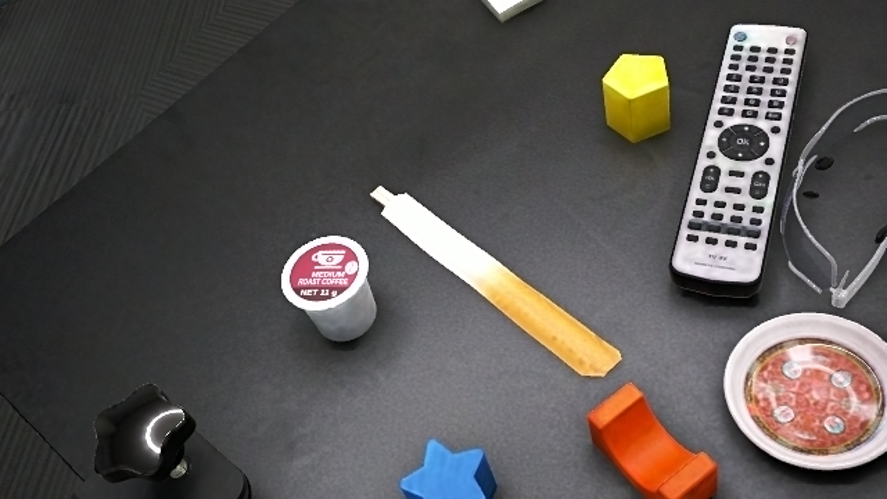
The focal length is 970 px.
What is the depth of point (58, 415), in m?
0.583
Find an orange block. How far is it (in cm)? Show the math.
Position in the image: (632, 453)
Opposite edges: (627, 478), (669, 435)
Size in the image = √((669 − 627)² + (478 − 435)²) = 60 px
True size ≈ 3.0 cm
Distance = focal length × true size / size in the image = 970 × 3.0 / 60 = 48.5 cm
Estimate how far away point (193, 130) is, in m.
0.715
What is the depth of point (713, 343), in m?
0.520
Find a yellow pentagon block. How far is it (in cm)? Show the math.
Position in the image: (631, 75)
Opposite edges: (634, 55), (638, 141)
Size in the image = √((638 − 634)² + (141 − 55)²) = 86 px
True size ≈ 5.3 cm
Distance = focal length × true size / size in the image = 970 × 5.3 / 86 = 59.8 cm
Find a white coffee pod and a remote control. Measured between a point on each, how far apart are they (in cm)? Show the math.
White coffee pod: at (344, 265), depth ≈ 54.6 cm
Remote control: at (747, 111), depth ≈ 58.4 cm
Gap in the image plane ≈ 25.6 cm
Depth gap = 58.4 − 54.6 = 3.8 cm
Distance = √(gap in the image plane² + depth gap²) = √(25.6² + 3.8²) = 25.9 cm
